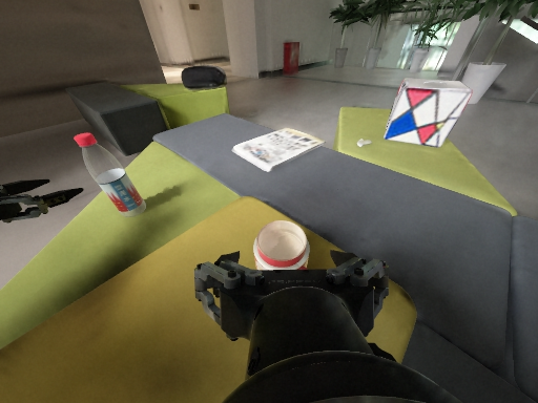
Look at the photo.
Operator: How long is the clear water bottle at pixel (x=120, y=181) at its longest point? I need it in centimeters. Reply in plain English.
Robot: 20.0 cm, roughly.
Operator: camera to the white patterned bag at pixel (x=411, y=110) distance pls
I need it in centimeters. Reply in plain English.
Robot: Estimated at 74.2 cm.
